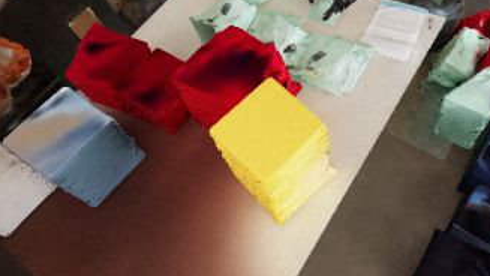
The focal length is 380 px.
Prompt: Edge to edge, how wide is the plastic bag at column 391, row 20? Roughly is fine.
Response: Roughly 0.3m

